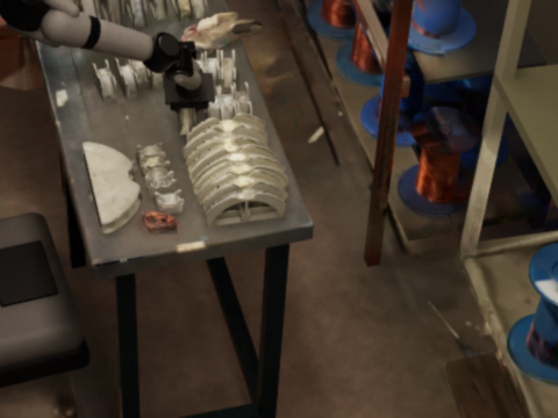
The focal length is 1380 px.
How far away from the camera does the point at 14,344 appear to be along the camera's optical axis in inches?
136.32

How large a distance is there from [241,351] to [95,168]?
2.580 ft

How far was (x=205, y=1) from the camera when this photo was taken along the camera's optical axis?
3.203 metres

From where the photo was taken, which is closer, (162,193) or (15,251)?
(162,193)

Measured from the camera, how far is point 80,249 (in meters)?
3.860

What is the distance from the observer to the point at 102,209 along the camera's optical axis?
271.8 centimetres

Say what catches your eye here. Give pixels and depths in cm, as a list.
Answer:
- half disc plate (112, 215): 270.8 cm
- flanged curved former (226, 166): 276.7 cm
- work glove (210, 30): 314.3 cm

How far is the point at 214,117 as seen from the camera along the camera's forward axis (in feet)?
9.374

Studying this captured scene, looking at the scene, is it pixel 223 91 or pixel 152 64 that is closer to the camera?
pixel 152 64

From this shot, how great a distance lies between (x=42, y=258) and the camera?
3653mm

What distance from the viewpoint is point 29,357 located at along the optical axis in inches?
137.47

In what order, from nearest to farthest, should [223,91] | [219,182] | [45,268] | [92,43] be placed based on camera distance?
[92,43] → [219,182] → [223,91] → [45,268]

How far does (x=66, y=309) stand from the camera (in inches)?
139.49

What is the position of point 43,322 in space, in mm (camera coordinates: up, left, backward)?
(-287, 596, -3507)

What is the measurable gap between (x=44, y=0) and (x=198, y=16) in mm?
734

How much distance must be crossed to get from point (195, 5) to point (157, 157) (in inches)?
20.59

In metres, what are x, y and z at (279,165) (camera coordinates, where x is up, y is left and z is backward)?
(0.089, -0.001, -2.812)

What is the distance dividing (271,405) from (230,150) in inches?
28.97
